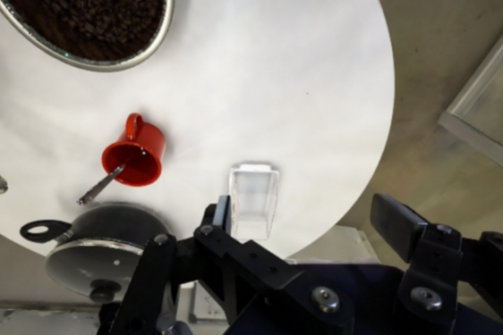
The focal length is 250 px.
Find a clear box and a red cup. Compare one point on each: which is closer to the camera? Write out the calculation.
Clear box: pixel (251, 214), depth ≈ 49.2 cm
Red cup: pixel (132, 135), depth ≈ 39.1 cm
Compare the depths: 39.1 < 49.2
Closer to the camera: red cup
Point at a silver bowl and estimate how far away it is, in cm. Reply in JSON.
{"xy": [17, 5], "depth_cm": 28.5}
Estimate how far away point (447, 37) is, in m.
1.088
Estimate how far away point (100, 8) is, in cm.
32.4
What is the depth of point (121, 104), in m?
0.428
